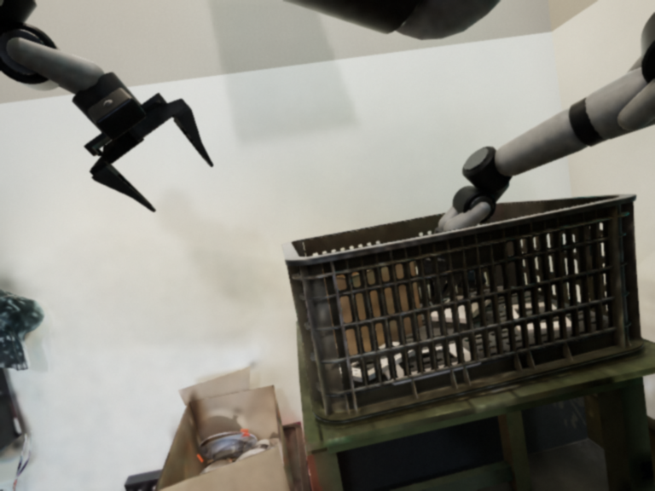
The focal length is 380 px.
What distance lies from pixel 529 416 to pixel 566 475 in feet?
0.49

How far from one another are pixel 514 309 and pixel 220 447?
64.7cm

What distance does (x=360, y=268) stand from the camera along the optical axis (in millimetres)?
443

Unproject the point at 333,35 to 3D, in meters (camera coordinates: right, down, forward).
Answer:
(0.014, -0.513, 0.925)

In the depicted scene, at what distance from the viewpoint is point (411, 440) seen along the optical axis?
1.02 m

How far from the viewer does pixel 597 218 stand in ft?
1.59

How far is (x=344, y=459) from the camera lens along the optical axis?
100.1cm

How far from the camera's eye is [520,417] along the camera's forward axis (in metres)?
0.93

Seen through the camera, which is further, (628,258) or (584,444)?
(584,444)

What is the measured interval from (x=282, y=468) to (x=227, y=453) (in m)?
0.30

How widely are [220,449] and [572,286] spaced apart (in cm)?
72.5

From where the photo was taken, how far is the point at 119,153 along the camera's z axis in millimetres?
468

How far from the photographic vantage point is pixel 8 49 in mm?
367

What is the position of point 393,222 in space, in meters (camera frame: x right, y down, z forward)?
(0.133, -0.045, 0.762)

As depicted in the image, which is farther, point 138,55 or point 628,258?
point 138,55

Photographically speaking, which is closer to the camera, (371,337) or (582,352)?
(371,337)

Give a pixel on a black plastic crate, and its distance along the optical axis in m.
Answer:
(612, 324), 0.506 m

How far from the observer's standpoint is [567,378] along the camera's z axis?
1.557ft
